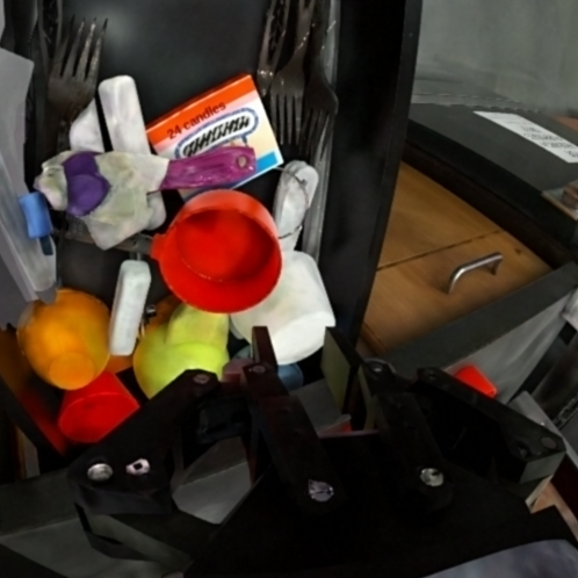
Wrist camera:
> Now find how far the red cup located at (243, 258) is from the fork located at (293, 79). Tell me briefly.
It comes to 0.126 m.
> Relative to the camera, is the purple handled utensil located at (142, 178) farther off than the fork located at (293, 79)?
nope
> what is distance of the surface at (302, 474) to the camera
Tell me briefly.
It's 0.076 m away.
> the depth at the red cup located at (243, 258)? Tell me briefly.
The red cup located at (243, 258) sits about 0.267 m away.
> Measure the surface at (576, 306) to the surface at (53, 541), straight line. Tell me briefly.
It comes to 0.582 m.
> what is distance between the surface at (302, 474) and the purple handled utensil located at (142, 178)
Tell me briefly.
Around 0.178 m.
